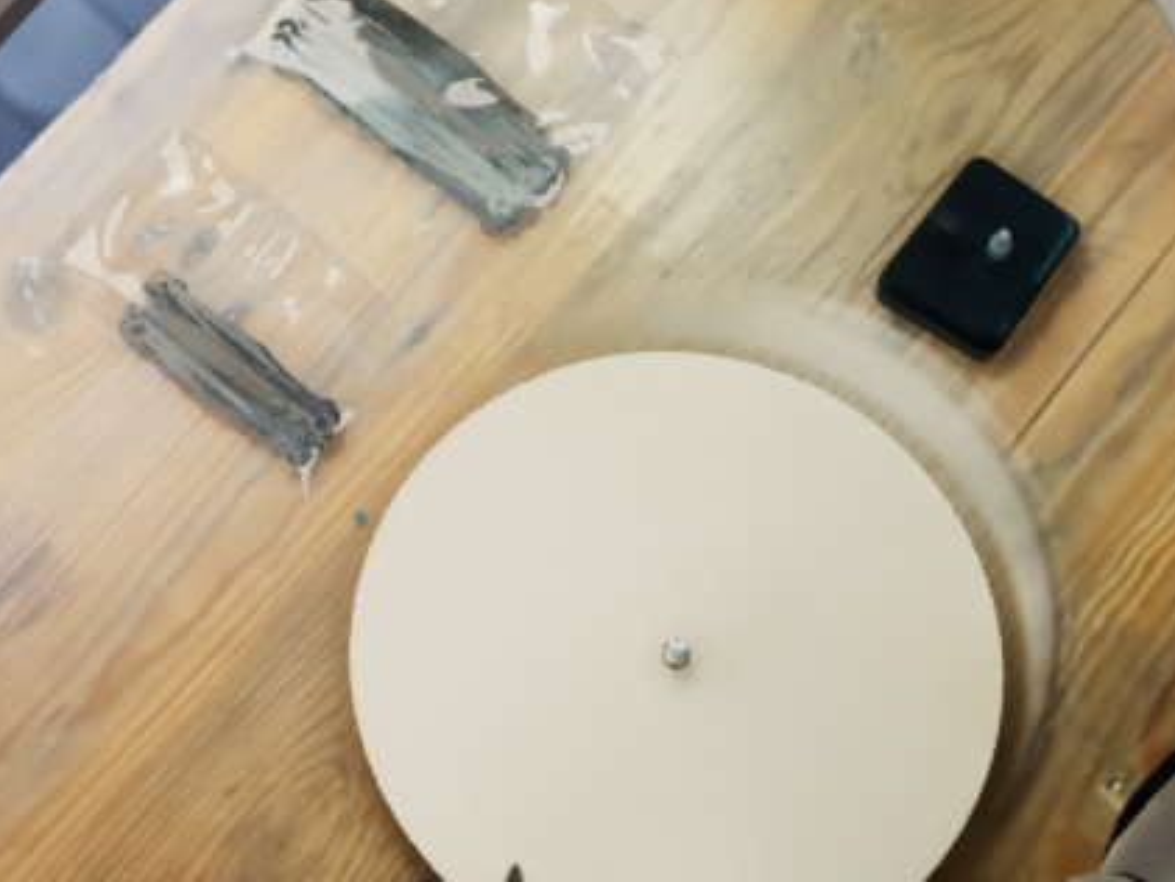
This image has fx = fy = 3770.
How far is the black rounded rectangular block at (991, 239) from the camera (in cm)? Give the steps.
Physical span ≈ 6.2 cm
Endpoints: (927, 331), (1029, 187)
Span in the image = √((1029 - 927)² + (331 - 187)²) = 176 px
Depth = focal length × physical span / span in the image = 3770 × 6.2 / 176 = 132.8 cm
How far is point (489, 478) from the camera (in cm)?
123.6
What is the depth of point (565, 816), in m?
1.19
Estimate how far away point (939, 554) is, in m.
1.22
